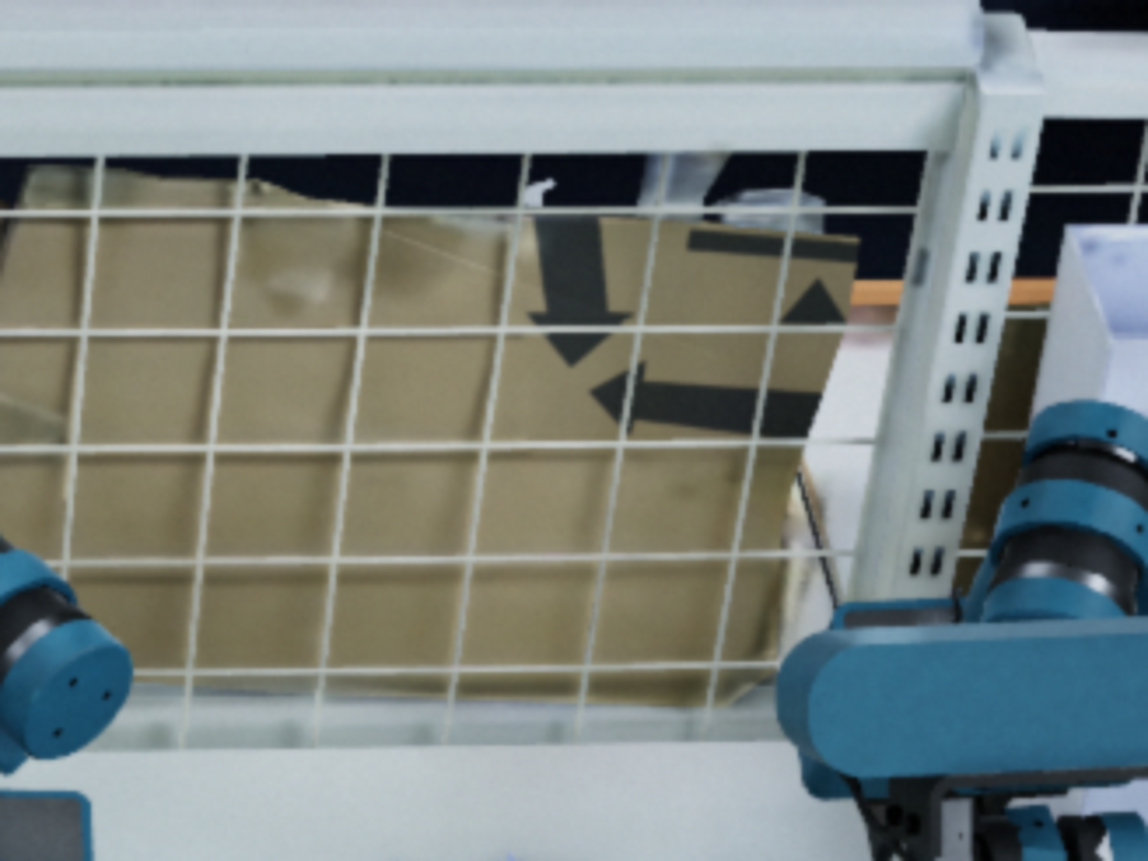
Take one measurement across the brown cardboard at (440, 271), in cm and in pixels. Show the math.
Actual size ≈ 5.9 cm
Edge pixels: (375, 271), (507, 271)
Size in the image = 507 - 375 = 132 px
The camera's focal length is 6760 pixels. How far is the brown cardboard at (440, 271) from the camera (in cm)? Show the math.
Depth = focal length · actual size / size in the image = 6760 · 5.9 / 132 = 302.2 cm
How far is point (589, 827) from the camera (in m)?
3.093
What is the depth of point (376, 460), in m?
3.032
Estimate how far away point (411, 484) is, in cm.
304.4
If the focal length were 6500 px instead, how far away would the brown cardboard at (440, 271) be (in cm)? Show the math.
Depth = focal length · actual size / size in the image = 6500 · 5.9 / 132 = 290.5 cm
